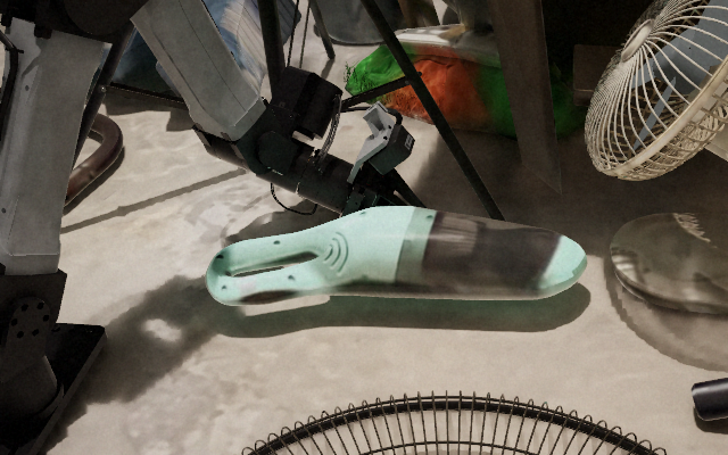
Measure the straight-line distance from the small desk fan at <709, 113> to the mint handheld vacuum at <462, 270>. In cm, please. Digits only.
25.0

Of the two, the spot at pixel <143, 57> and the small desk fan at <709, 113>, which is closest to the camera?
small desk fan at <709, 113>

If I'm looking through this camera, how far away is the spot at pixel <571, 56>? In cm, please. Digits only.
105.5

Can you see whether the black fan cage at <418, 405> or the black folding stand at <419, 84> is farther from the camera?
black folding stand

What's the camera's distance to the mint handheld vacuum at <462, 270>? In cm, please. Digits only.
71.7

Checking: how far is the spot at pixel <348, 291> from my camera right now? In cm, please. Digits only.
75.5

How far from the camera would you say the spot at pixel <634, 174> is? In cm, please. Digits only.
65.4

